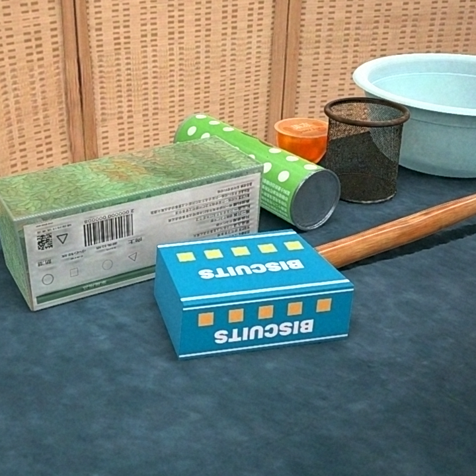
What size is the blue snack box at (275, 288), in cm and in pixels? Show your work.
Actual size: about 16.4 cm
Edges: (157, 303), (349, 280)
Size in pixels = sqrt((349 - 157)^2 + (303 - 280)^2) = 193 px
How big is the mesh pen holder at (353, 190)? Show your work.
Actual size: about 13.3 cm
Edges: (367, 97), (367, 204)
Size in pixels = 204 - 97 = 107 px
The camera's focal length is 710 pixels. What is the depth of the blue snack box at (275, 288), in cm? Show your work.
Distance = focal length * actual size / size in pixels = 710 * 16.4 / 193 = 60.3 cm
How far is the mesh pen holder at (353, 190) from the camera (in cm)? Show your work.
Distance = focal length * actual size / size in pixels = 710 * 13.3 / 107 = 88.3 cm
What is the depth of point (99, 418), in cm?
51.3
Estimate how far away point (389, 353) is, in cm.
57.7
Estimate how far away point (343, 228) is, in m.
0.77
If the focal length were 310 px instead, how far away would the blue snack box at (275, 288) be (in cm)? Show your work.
Distance = focal length * actual size / size in pixels = 310 * 16.4 / 193 = 26.3 cm
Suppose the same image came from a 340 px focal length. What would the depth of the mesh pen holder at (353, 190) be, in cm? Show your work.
Distance = focal length * actual size / size in pixels = 340 * 13.3 / 107 = 42.3 cm
